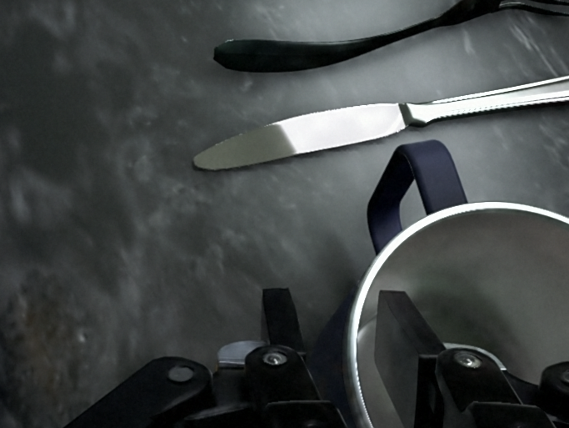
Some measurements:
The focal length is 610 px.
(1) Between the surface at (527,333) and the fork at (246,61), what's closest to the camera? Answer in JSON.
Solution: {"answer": "surface at (527,333)"}
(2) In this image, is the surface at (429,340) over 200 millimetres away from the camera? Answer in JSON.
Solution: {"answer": false}
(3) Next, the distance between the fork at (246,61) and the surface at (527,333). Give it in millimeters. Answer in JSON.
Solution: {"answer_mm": 169}
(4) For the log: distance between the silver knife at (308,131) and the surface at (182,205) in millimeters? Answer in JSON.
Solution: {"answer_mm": 70}
